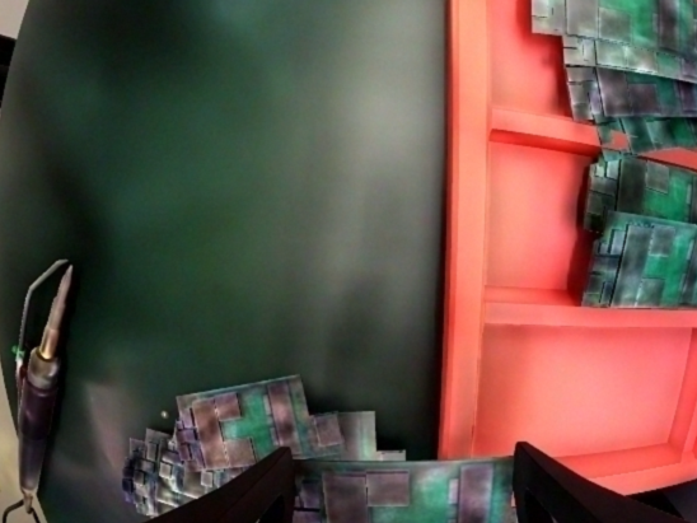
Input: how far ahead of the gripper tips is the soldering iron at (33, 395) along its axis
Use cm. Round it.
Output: about 3 cm
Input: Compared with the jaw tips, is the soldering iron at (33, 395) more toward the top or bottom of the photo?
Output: top
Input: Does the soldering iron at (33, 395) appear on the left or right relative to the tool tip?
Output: left
